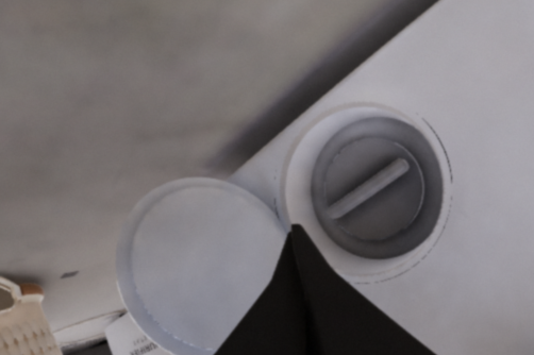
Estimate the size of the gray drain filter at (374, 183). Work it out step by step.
Physical size: about 6.5 cm
Opposite edges: (374, 138), (374, 240)
Size in the image = 240 - 138 = 102 px
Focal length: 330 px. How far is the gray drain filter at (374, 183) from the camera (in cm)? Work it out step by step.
Depth = focal length * physical size / size in the image = 330 * 6.5 / 102 = 21.0 cm
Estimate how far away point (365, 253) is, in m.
0.216
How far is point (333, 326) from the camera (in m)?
0.053
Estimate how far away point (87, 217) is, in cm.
22.7
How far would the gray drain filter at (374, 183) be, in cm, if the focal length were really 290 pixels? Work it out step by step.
Depth = focal length * physical size / size in the image = 290 * 6.5 / 102 = 18.5 cm
